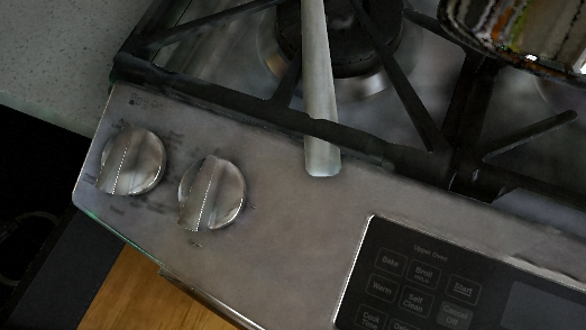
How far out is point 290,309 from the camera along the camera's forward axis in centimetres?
33.9

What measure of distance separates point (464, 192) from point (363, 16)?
0.158 metres

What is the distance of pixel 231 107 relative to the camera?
0.355 meters

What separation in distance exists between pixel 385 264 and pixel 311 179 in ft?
0.256

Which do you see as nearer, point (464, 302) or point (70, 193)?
point (464, 302)

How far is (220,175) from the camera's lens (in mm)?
341

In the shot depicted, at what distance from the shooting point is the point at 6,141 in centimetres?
62.2

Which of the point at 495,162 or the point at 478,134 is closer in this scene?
the point at 478,134

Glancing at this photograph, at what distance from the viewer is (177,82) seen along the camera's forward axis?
36.7cm

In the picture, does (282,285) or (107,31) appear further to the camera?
(107,31)

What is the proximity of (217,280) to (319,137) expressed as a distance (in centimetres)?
12.8

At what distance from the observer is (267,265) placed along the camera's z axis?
34.5 centimetres

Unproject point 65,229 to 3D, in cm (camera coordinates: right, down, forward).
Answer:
(-21.4, 6.0, 44.5)

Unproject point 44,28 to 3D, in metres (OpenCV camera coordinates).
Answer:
(-0.243, -0.133, 0.458)

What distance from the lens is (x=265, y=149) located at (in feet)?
1.161

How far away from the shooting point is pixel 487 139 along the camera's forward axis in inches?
16.16

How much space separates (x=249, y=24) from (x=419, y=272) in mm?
293
